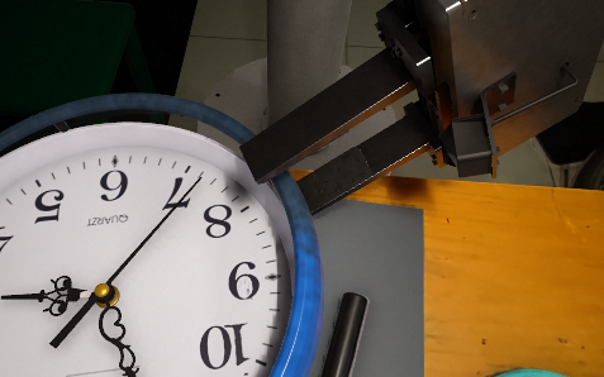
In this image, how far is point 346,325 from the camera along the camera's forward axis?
29.6cm

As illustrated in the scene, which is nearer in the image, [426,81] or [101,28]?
[426,81]

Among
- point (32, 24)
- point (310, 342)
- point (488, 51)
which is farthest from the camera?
point (32, 24)

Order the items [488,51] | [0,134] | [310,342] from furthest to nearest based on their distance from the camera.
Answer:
[0,134]
[310,342]
[488,51]

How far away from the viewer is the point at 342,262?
334 millimetres

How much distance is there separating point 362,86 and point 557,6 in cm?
8.8

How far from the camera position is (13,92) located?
86.0 centimetres

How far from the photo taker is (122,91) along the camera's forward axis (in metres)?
1.62

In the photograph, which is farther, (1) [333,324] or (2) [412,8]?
(1) [333,324]

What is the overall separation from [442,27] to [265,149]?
3.90 inches

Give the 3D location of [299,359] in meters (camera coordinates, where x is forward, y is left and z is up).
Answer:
(0.231, 0.001, -0.080)

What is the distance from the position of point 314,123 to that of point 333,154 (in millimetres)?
968

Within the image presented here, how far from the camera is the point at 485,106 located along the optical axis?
238 millimetres

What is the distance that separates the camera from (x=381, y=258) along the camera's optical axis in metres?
0.34

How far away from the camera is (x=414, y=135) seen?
11.52 inches

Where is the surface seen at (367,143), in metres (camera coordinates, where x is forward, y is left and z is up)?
(0.301, -0.040, 0.027)

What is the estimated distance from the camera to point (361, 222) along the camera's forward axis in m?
0.35

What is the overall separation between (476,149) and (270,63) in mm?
835

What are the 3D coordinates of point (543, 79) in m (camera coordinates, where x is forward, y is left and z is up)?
(0.261, -0.127, 0.057)

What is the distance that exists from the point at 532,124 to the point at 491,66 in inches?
3.75

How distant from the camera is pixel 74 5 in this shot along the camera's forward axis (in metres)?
0.99

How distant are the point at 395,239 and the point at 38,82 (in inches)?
30.92

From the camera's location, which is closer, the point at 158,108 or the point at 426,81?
the point at 426,81
